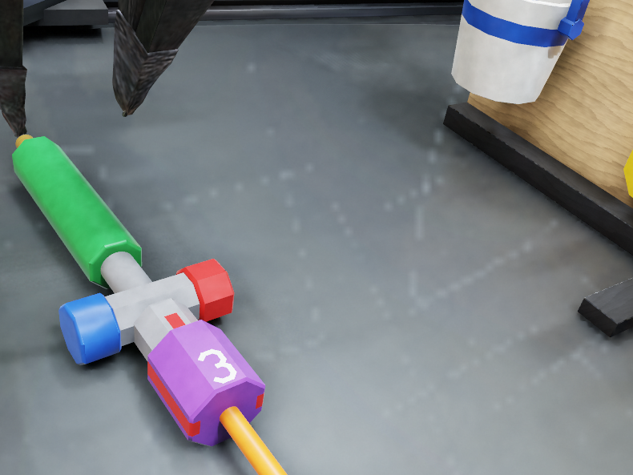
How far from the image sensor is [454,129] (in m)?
0.386

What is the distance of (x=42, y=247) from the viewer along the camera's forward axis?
10.20 inches

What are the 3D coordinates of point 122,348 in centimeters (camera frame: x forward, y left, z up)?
(22.5, 6.2, -3.6)

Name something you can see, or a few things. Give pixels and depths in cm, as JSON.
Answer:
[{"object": "nozzle", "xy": [215, 402], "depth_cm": 18.7}, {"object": "torch", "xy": [40, 159], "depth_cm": 27.0}, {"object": "pail", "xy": [497, 21], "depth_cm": 30.2}]

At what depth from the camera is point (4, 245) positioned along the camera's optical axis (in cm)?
25.7

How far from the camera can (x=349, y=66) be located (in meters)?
0.442

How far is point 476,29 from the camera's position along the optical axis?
312mm

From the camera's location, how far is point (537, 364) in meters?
0.248

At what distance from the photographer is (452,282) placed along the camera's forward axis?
279 millimetres

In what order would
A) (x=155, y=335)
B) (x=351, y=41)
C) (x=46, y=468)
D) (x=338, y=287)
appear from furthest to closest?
(x=351, y=41) > (x=338, y=287) > (x=155, y=335) > (x=46, y=468)

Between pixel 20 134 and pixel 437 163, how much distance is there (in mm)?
205

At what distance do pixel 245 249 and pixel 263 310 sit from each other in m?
0.036

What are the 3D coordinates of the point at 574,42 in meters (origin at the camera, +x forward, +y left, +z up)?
(0.330, -0.118, 0.089)

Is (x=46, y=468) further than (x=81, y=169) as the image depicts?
No

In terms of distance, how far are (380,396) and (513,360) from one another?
0.054 meters

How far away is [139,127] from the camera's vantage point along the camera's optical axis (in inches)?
13.47

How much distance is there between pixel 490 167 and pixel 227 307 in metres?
0.186

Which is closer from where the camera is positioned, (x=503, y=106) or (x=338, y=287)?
(x=338, y=287)
